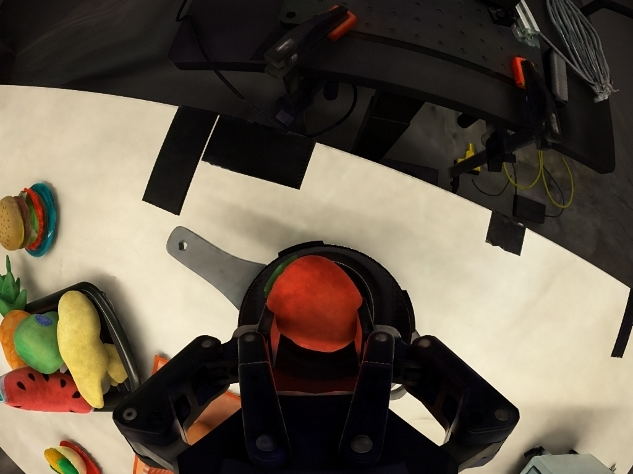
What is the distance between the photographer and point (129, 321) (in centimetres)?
26.3

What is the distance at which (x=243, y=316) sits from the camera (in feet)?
0.604

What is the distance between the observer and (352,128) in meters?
1.041

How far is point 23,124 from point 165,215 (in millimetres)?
350

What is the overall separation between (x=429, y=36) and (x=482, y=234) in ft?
0.685

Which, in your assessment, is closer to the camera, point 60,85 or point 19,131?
point 19,131

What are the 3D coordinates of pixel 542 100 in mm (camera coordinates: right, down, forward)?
(218, -132, 198)

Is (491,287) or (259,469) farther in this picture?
(491,287)

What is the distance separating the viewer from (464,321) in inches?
10.10

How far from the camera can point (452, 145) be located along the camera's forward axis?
1.034m

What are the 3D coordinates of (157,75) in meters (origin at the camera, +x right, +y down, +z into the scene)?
(-0.730, -0.745, 1.052)

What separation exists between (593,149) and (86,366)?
2.076 feet

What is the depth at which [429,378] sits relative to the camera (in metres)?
0.117

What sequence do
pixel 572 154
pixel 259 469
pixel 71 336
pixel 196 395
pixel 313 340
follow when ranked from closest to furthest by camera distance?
pixel 259 469, pixel 196 395, pixel 313 340, pixel 71 336, pixel 572 154

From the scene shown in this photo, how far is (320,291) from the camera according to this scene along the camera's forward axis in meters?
0.137

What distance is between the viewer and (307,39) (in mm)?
201

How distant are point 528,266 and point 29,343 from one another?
53.1cm
